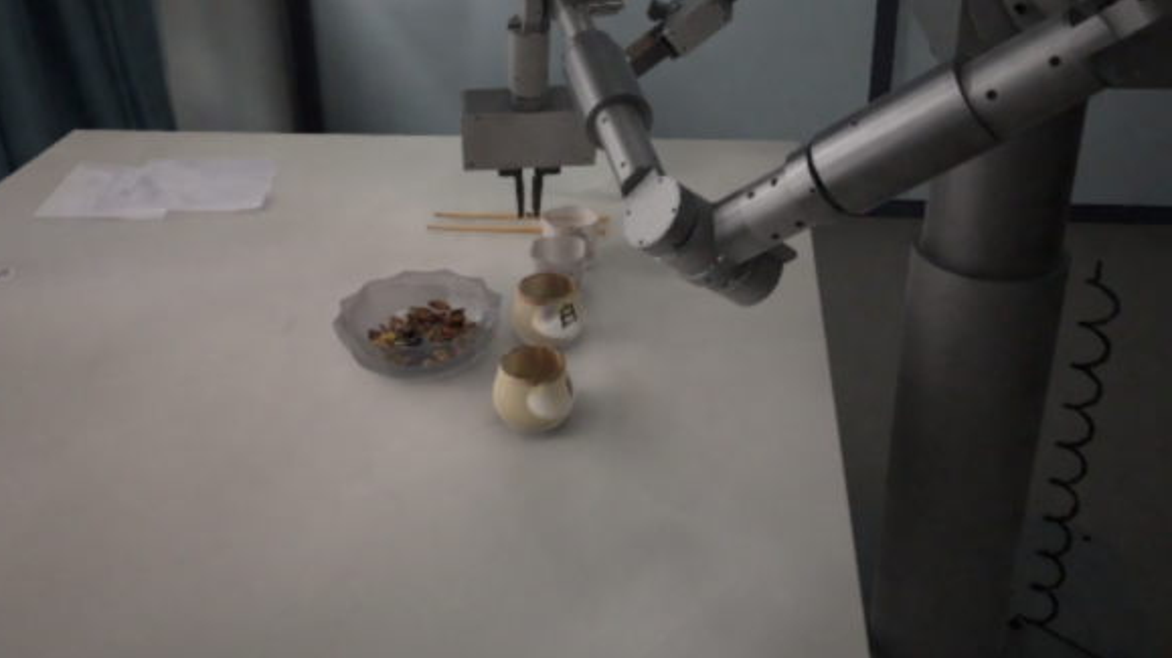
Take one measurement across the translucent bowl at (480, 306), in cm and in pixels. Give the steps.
True size ≈ 17.5 cm
Opposite edges: (335, 329), (499, 321)
Apparent size = √((499 - 335)² + (329 - 321)²) = 164 px
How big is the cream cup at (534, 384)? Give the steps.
True size ≈ 8.9 cm
Opposite edges: (534, 344), (534, 430)
Apparent size = 430 - 344 = 86 px
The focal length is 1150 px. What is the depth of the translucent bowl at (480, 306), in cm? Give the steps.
Depth = focal length × true size / apparent size = 1150 × 17.5 / 164 = 122.7 cm
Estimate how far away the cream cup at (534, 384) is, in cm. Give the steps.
Depth = focal length × true size / apparent size = 1150 × 8.9 / 86 = 119.0 cm
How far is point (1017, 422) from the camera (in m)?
1.221
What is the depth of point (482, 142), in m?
1.259
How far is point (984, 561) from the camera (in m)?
1.300
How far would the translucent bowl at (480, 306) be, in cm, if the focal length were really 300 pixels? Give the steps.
Depth = focal length × true size / apparent size = 300 × 17.5 / 164 = 32.0 cm
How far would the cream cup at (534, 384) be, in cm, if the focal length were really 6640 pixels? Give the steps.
Depth = focal length × true size / apparent size = 6640 × 8.9 / 86 = 687.2 cm
